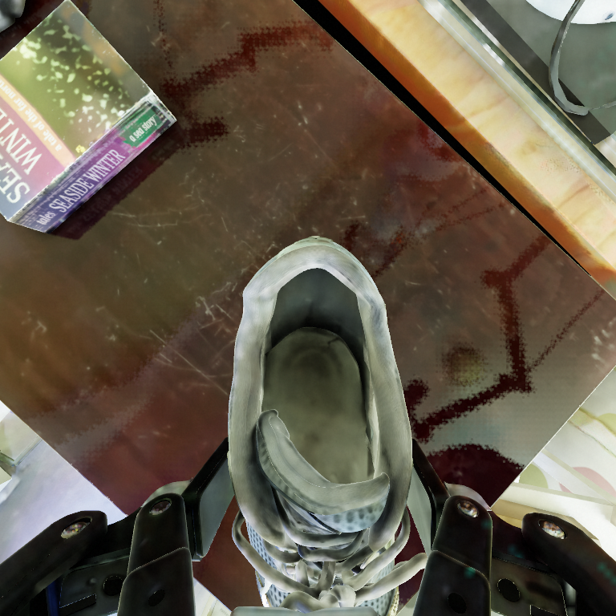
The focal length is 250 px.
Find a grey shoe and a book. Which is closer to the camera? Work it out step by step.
Grey shoe: at (299, 419), depth ~ 16.4 cm
Book: at (50, 138), depth ~ 21.1 cm
Comparison: 16.4 < 21.1
Closer: grey shoe
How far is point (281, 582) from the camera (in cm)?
7.9
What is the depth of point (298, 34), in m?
0.25
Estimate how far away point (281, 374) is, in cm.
16.0
